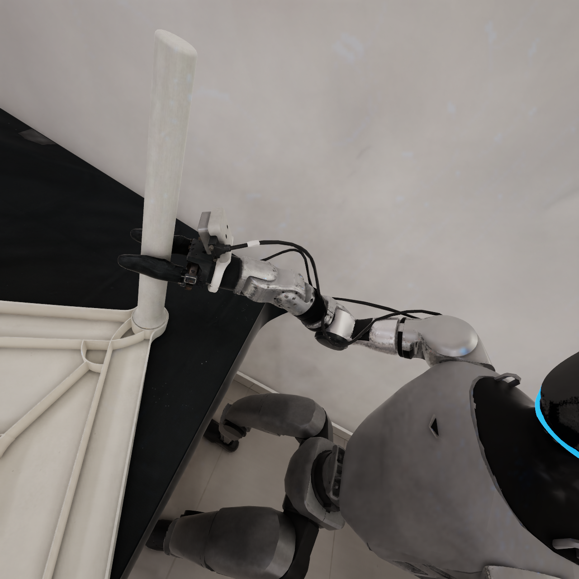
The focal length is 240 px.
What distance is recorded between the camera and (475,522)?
203 mm

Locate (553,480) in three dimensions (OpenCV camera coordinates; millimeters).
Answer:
(221, 160, 202)

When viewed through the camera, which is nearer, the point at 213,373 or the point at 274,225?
the point at 213,373

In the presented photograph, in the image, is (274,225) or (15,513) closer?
(15,513)

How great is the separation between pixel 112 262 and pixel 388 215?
1.951ft

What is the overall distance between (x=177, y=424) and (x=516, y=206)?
707 mm

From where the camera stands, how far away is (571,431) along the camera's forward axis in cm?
18.5

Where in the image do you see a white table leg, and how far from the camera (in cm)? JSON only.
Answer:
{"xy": [165, 107], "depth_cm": 19.0}

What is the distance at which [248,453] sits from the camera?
3.554 ft

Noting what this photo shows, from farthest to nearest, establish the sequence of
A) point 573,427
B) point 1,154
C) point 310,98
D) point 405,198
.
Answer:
point 1,154 → point 405,198 → point 310,98 → point 573,427

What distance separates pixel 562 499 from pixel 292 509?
0.426 meters

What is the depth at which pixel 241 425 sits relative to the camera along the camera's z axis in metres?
0.745

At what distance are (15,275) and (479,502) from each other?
705mm

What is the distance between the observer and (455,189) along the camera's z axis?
44.7cm

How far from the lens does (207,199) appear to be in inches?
24.12

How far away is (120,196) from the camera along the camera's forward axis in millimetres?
625

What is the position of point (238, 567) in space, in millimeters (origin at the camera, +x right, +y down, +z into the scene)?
(-88, 476, 414)

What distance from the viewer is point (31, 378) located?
35.0cm
